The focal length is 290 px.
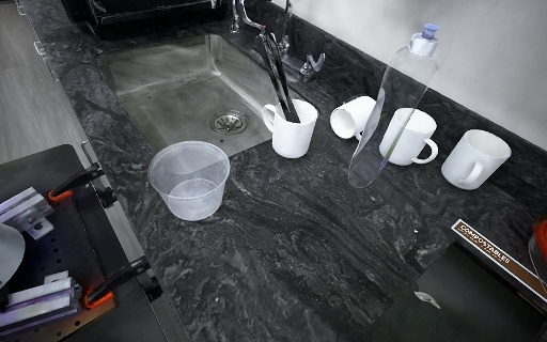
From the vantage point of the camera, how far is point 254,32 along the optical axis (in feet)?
3.17

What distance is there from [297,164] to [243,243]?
0.20 meters

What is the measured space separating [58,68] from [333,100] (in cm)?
68.8

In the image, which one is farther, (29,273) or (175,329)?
(175,329)

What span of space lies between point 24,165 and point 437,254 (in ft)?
2.82

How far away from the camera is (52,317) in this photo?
0.42 meters

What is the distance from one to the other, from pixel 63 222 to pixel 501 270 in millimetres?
761

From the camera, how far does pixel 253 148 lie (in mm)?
580

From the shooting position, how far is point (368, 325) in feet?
1.22

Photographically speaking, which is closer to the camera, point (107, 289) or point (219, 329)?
point (219, 329)

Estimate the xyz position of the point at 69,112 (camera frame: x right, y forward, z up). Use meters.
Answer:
(-1.354, 1.911, 0.387)

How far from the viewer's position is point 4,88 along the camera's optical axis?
2.03 m

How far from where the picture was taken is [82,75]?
70.0cm

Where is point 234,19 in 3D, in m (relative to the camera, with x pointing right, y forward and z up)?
(-0.125, 0.923, 0.486)

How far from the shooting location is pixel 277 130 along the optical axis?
533 millimetres

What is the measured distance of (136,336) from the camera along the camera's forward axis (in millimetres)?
444

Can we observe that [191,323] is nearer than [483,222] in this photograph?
Yes

